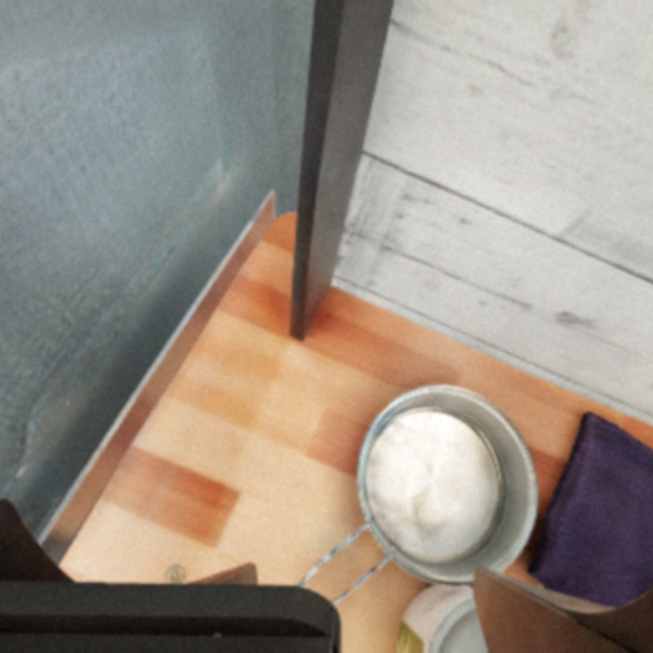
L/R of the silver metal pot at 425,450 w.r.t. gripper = right
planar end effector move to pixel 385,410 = 0.9cm right, then 1.0cm up
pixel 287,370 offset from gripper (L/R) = 4.9cm left
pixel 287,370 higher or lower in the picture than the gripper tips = higher
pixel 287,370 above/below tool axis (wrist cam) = 1.8cm up
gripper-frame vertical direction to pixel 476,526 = down
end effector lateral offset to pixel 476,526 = 6.2cm right
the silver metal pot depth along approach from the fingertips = 10.5cm
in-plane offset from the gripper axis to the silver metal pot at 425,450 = 3.4cm right, then 2.5cm down
